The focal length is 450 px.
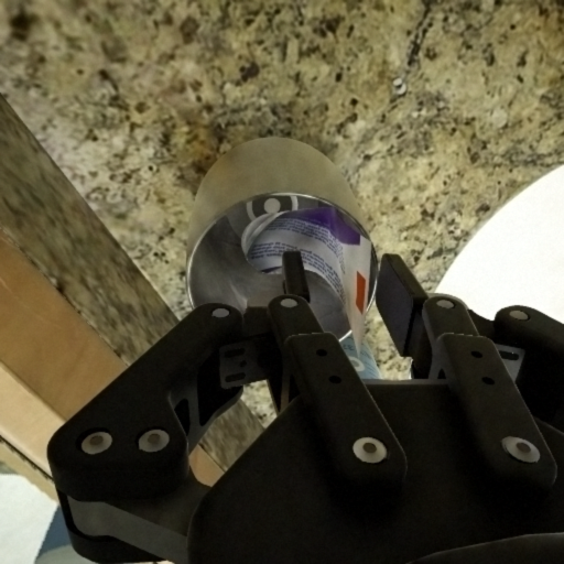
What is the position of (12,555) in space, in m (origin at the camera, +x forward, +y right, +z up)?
(0.150, -0.091, -0.092)

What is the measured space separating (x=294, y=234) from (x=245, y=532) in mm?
164

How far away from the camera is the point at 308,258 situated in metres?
0.203

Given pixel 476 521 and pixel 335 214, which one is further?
pixel 335 214

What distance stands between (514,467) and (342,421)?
0.028 m

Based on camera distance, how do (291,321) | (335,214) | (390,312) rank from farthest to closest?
(335,214), (390,312), (291,321)

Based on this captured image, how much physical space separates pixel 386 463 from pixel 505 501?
2.1cm

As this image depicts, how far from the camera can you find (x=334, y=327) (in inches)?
8.11

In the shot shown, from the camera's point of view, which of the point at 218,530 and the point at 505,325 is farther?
the point at 505,325

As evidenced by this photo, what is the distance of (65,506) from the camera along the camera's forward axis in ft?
0.271

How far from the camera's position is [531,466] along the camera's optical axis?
71mm

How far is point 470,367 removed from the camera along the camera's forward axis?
0.309ft

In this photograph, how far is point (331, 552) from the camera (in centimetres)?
6.4

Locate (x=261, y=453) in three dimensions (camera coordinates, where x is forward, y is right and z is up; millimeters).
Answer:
(80, -4, -31)

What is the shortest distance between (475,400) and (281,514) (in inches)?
1.67

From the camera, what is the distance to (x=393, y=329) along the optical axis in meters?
0.152

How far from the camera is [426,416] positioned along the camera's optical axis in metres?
0.090

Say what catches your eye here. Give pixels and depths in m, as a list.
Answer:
- toothpaste tube [264,245]: 0.229 m
